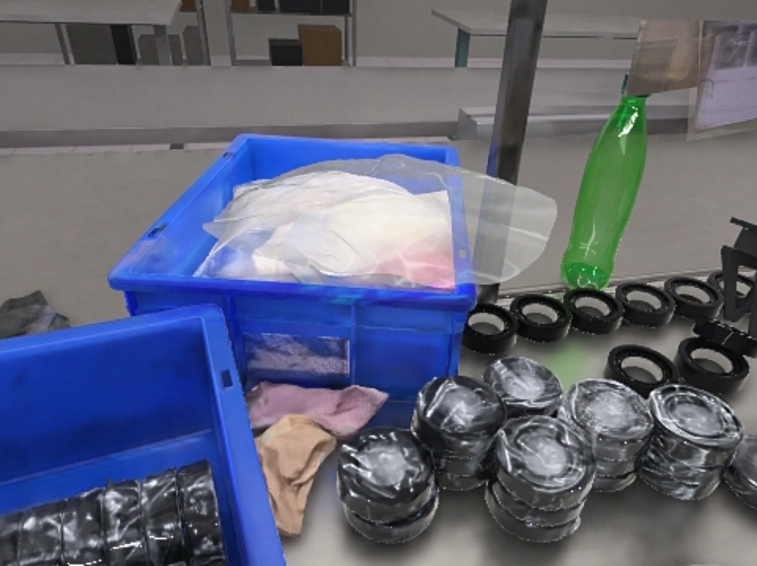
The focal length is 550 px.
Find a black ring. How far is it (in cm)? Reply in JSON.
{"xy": [751, 343], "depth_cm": 59.3}
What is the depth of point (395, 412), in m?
0.54
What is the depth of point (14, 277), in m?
0.69
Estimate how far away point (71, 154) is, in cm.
103.0
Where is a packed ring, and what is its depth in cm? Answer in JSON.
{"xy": [121, 546], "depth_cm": 33.5}
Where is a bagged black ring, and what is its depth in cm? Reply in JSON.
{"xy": [378, 486], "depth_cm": 41.3}
